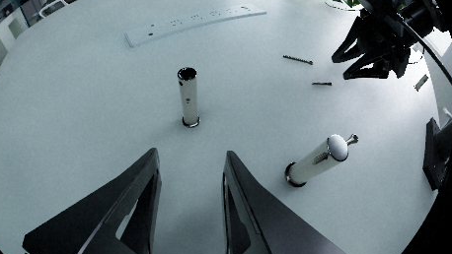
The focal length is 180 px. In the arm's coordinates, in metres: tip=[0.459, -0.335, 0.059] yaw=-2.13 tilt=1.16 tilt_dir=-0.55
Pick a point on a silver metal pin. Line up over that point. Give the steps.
Silver metal pin: at (186, 90)
Where the gripper would land: (194, 179)
Error right in the image: about -0.006 m
Error up in the image: about 0.053 m
Image right, in the arm's axes = (cos(yaw), sin(yaw)) = (cos(-2.13), sin(-2.13)) = (-0.531, -0.848)
Image up, in the arm's axes = (-sin(yaw), cos(yaw)) = (0.848, -0.531)
Move = error right * image right + error up * image up = -0.006 * (-0.531, -0.848) + 0.053 * (0.848, -0.531) = (0.048, -0.023) m
New position = tip + move = (0.459, -0.335) + (0.048, -0.023) = (0.507, -0.358) m
Distance to move = sqrt(0.048^2 + (-0.023)^2) = 0.053 m
Lined up already (within 0.02 m)? 0.053 >= 0.02, so no
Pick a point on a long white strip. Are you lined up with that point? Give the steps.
Long white strip: at (132, 38)
Where the gripper would land: (194, 179)
Error right in the image: about -0.112 m
Error up in the image: about 0.212 m
Image right, in the arm's axes = (cos(yaw), sin(yaw)) = (cos(-2.13), sin(-2.13)) = (-0.531, -0.848)
Image up, in the arm's axes = (-sin(yaw), cos(yaw)) = (0.848, -0.531)
Move = error right * image right + error up * image up = -0.112 * (-0.531, -0.848) + 0.212 * (0.848, -0.531) = (0.239, -0.018) m
New position = tip + move = (0.459, -0.335) + (0.239, -0.018) = (0.698, -0.353) m
Distance to move = sqrt(0.239^2 + (-0.018)^2) = 0.240 m
Lined up (within 0.02 m)? 0.240 >= 0.02, so no
